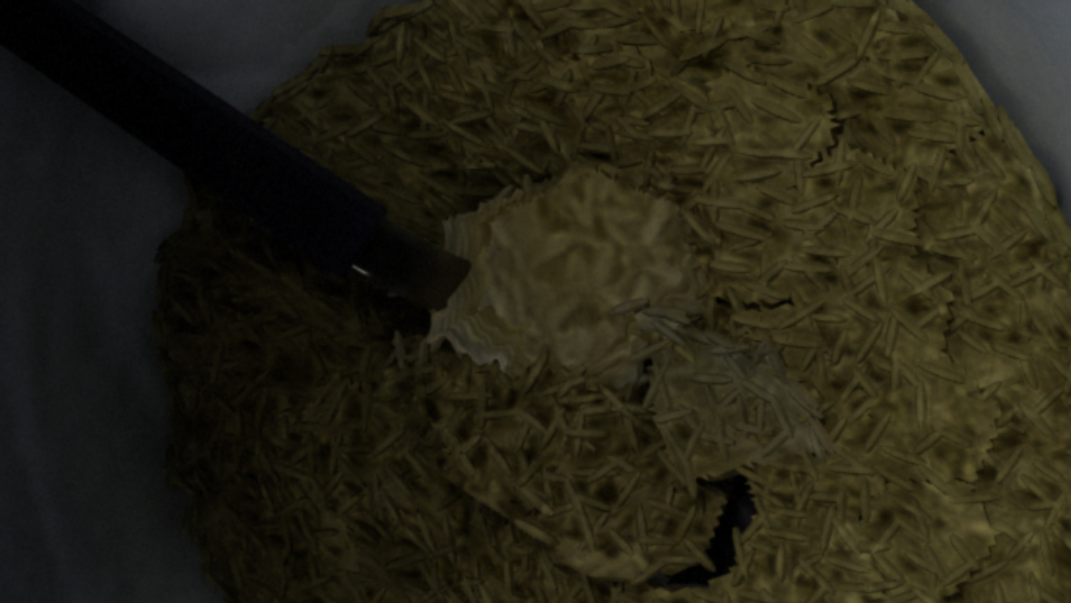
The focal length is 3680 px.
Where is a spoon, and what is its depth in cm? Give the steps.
Location: (272, 178)
Edge pixels: (203, 185), (248, 117)
Size in pixels = √((248 - 203)² + (185 - 117)²) = 82 px
True size ≈ 1.2 cm
Depth = focal length · true size / size in pixels = 3680 · 1.2 / 82 = 53.9 cm
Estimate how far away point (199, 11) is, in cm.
55.7
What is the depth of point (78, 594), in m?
0.577
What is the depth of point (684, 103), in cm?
54.2
